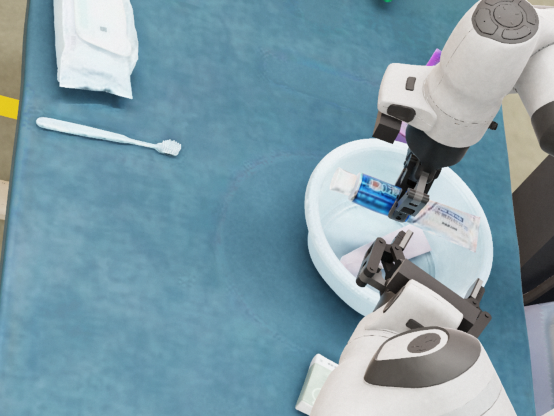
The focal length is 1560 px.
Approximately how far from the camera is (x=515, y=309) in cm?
206.8

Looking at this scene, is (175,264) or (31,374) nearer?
(31,374)

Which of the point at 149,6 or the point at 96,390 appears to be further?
the point at 149,6

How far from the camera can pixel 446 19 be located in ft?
7.585

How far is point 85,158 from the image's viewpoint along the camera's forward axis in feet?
6.332

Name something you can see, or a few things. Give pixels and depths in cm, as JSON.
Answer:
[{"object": "wet wipes pack", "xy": [83, 43], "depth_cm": 195.1}, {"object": "toothbrush", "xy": [52, 123], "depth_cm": 192.8}]

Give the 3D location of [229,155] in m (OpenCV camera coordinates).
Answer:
(-0.061, -0.068, 2.020)

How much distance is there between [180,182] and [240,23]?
0.970ft

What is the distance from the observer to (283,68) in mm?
2136

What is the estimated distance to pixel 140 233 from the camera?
1903 millimetres

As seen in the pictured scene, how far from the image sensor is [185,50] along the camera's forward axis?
6.840 feet

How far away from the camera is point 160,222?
6.308ft

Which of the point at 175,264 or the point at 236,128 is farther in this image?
the point at 236,128

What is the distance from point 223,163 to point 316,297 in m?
0.213

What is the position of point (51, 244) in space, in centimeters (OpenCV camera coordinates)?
(-26.6, 4.3, 184.6)

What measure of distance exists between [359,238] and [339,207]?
0.165ft

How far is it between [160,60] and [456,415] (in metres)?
0.820

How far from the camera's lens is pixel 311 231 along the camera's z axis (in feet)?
6.207
